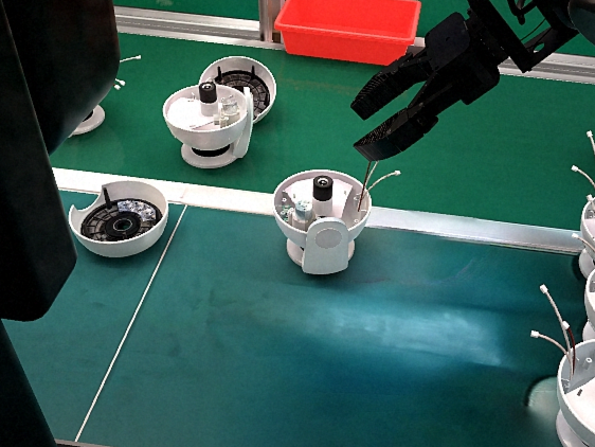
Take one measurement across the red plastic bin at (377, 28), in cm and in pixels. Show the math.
True size ≈ 25.1 cm
Opposite edges: (277, 18), (415, 34)
Size in the image = √((415 − 277)² + (34 − 18)²) = 139 px
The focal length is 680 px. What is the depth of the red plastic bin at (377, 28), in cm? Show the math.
Depth = focal length × true size / size in the image = 680 × 25.1 / 139 = 122.8 cm
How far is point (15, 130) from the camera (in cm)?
28.4
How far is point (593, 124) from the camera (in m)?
1.131
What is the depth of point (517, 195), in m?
0.980
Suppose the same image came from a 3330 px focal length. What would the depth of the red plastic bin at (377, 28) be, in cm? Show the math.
Depth = focal length × true size / size in the image = 3330 × 25.1 / 139 = 601.3 cm
